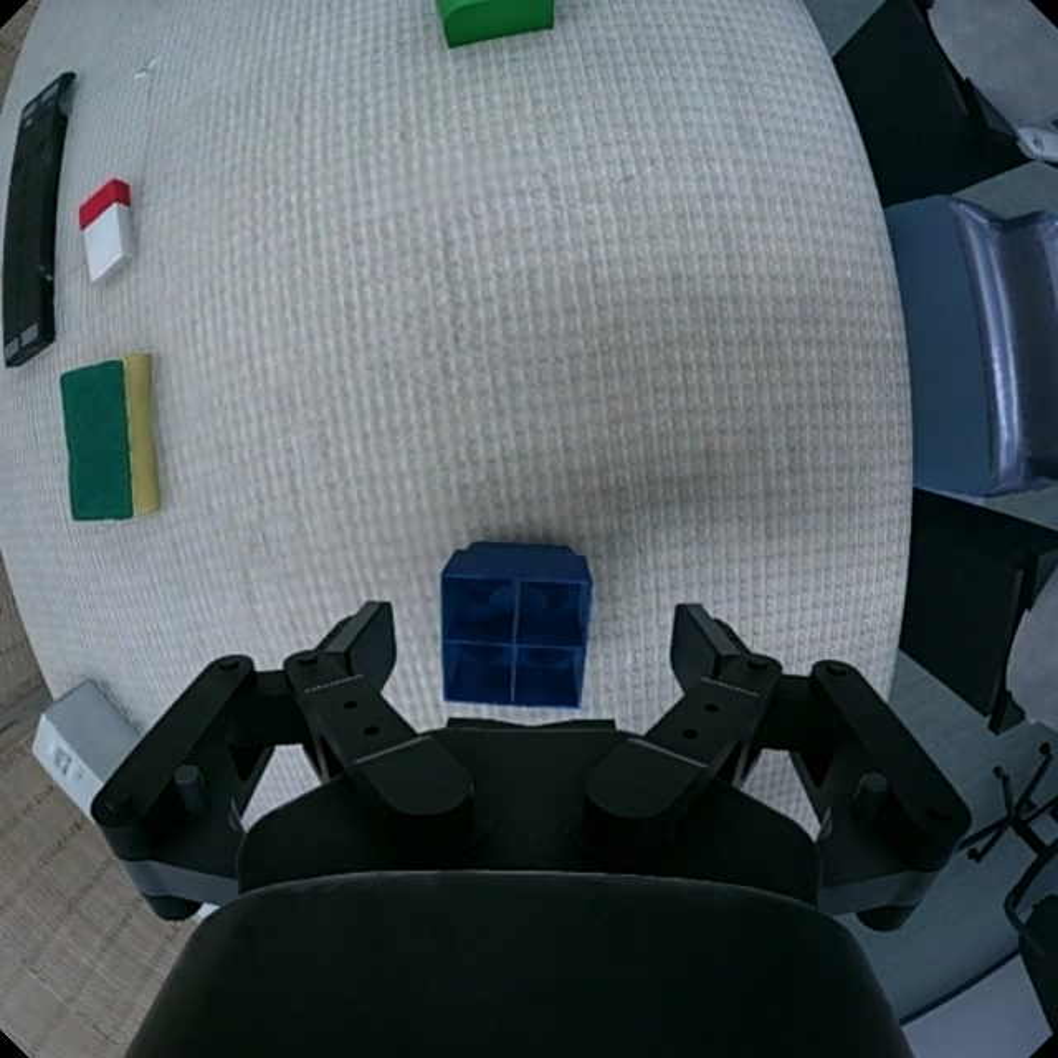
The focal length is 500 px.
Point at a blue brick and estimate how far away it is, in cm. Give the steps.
Position in the image: (490, 647)
Endpoints: (510, 705), (518, 542)
Size in the image = √((518 - 510)² + (705 - 542)²) = 163 px
True size ≈ 8.0 cm
Distance = focal length × true size / size in the image = 500 × 8.0 / 163 = 24.5 cm
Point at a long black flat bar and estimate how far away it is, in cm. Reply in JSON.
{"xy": [33, 273], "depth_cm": 20.4}
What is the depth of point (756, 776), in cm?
29.3
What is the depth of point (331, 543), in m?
0.26
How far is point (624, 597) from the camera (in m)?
0.27
